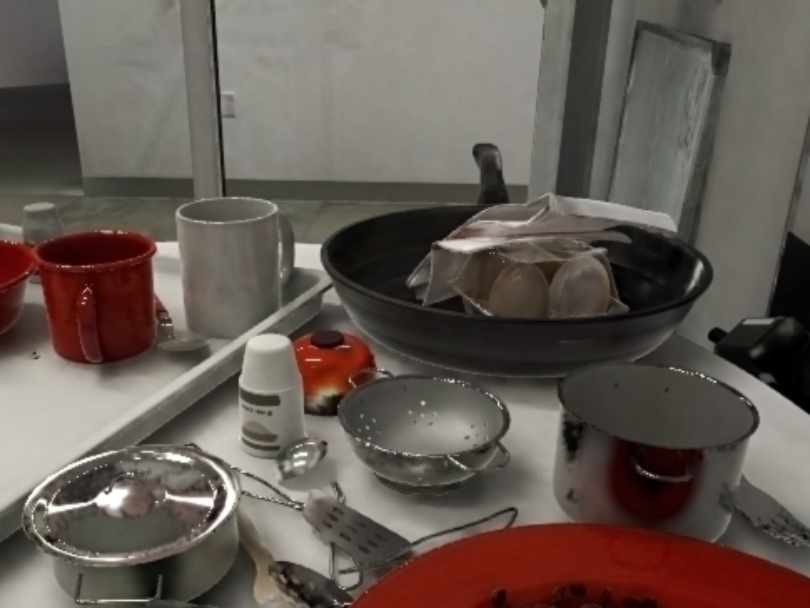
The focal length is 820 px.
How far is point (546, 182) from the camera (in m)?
1.286
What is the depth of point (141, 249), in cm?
64.5
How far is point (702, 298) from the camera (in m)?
1.223
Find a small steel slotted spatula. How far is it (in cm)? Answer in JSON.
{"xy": [324, 501], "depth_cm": 44.3}
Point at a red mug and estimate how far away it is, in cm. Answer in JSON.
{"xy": [97, 309], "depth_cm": 59.3}
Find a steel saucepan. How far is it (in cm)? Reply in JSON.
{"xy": [652, 451], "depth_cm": 38.0}
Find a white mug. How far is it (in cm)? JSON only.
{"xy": [222, 273], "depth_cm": 63.1}
